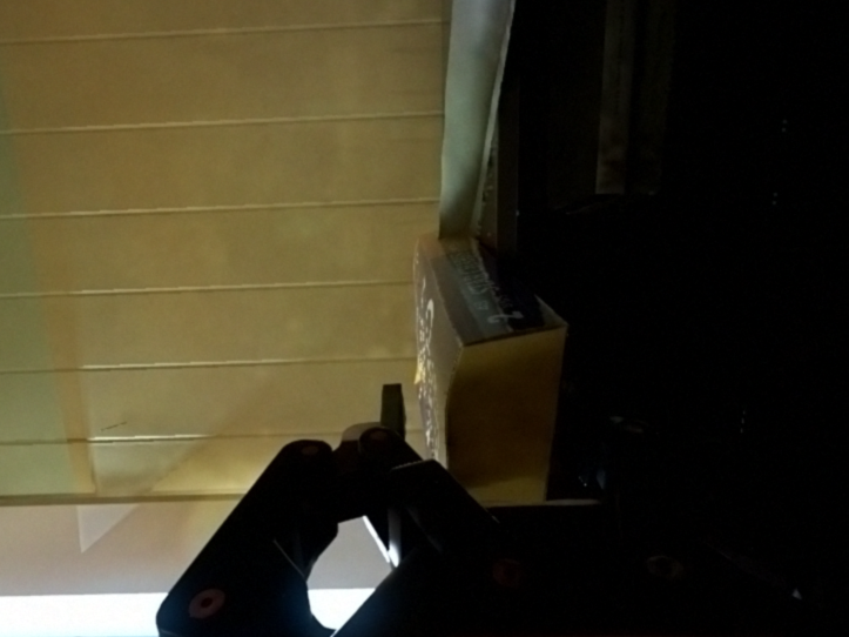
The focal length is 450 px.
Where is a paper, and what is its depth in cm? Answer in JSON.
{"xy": [485, 2], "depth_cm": 15.0}
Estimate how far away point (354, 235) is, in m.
0.473
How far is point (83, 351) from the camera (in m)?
0.501
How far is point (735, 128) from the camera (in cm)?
21.1
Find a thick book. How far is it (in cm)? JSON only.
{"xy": [509, 330], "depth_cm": 11.4}
